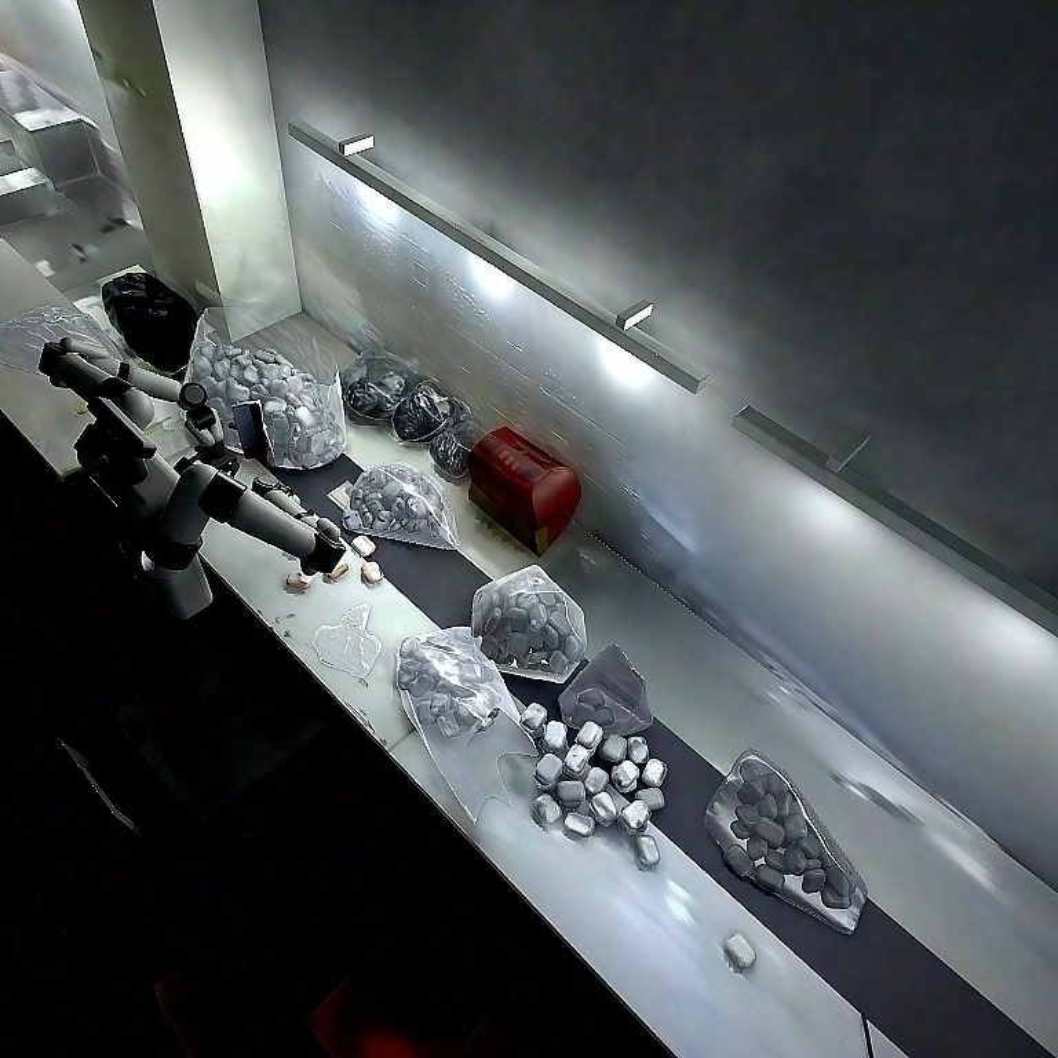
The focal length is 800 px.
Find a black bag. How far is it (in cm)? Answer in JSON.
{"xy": [137, 303], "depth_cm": 253.4}
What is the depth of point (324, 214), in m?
2.323
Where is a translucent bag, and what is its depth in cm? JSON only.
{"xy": [460, 719], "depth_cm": 173.8}
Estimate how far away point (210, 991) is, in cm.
189.9
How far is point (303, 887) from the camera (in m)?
2.275
